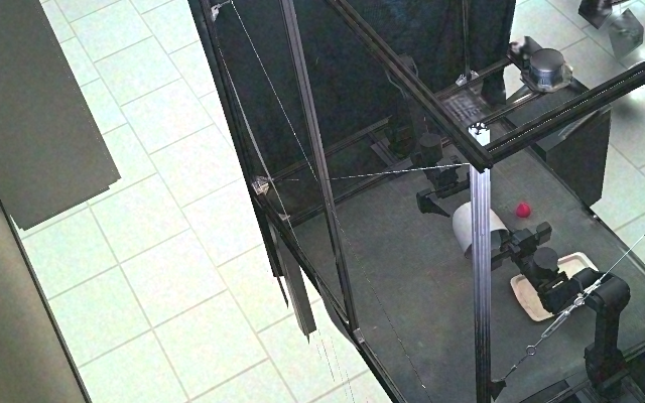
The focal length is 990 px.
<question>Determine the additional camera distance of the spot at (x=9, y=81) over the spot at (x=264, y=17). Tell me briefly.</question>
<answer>0.90 m more distance.</answer>
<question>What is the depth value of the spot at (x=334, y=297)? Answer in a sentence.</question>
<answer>The spot at (x=334, y=297) sits about 2.65 m away.</answer>
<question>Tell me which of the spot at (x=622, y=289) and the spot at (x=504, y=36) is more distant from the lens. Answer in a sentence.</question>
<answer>The spot at (x=504, y=36) is the more distant one.</answer>
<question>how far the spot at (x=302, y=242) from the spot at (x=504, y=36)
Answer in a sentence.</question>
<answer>It comes to 0.96 m.</answer>
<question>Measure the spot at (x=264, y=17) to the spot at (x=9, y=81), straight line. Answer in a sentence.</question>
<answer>The distance is about 1.31 m.</answer>
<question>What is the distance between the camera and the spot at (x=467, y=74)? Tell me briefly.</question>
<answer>3.06 m or so.</answer>
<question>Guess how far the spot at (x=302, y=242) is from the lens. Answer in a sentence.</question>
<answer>It's 2.80 m away.</answer>
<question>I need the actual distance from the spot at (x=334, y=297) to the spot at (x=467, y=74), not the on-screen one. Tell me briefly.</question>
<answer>Around 0.88 m.</answer>
